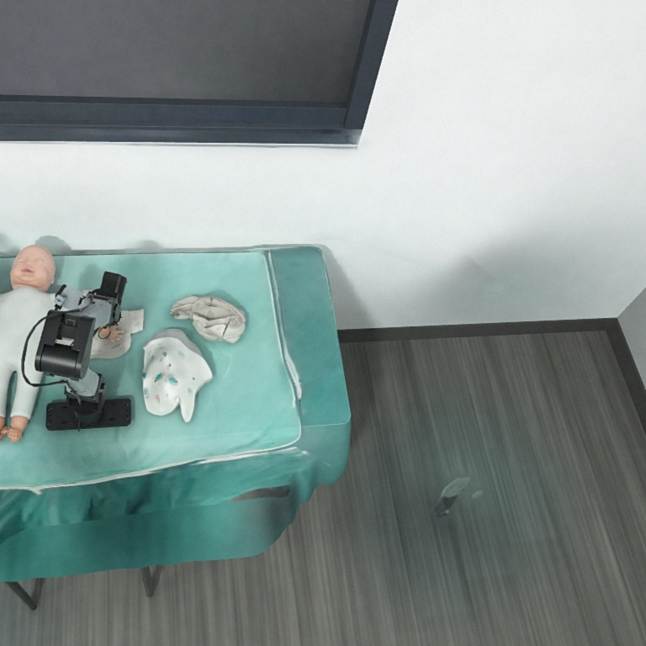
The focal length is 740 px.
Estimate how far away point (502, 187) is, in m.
2.17
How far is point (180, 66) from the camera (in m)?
1.68
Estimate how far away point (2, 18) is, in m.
1.51
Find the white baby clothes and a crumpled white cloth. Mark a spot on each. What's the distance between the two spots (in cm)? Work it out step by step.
White baby clothes: pixel (180, 384), depth ≈ 184.2 cm
Crumpled white cloth: pixel (225, 328), depth ≈ 196.0 cm
Difference in the image plane ≈ 17.1 cm
Depth difference = 196.0 − 184.2 = 11.8 cm
Straight-line distance = √(difference in the image plane² + depth difference²) = √(17.1² + 11.8²) = 20.8 cm
